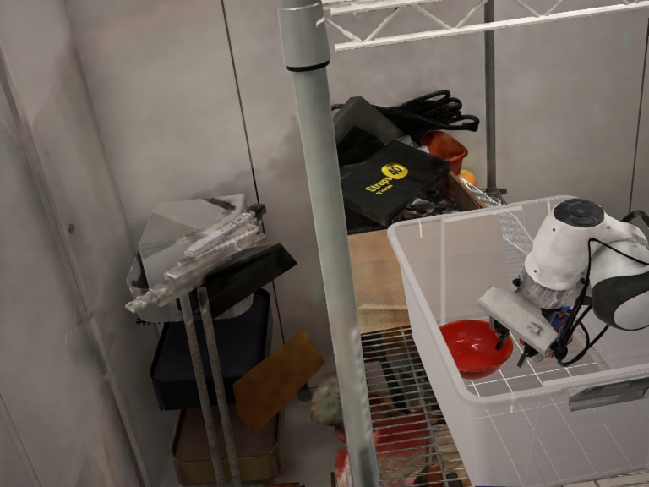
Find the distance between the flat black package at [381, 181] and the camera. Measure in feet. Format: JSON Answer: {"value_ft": 5.2}
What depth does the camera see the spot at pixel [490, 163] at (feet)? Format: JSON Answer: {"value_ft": 6.6}
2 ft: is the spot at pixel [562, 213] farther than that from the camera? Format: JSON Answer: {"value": true}
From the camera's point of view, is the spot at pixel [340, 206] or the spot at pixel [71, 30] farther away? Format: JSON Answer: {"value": "spot at pixel [71, 30]"}
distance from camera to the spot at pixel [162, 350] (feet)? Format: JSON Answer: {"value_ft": 6.5}
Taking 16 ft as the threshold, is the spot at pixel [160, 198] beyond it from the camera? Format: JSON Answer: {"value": false}
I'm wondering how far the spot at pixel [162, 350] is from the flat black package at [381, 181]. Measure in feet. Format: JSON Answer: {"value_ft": 2.7}
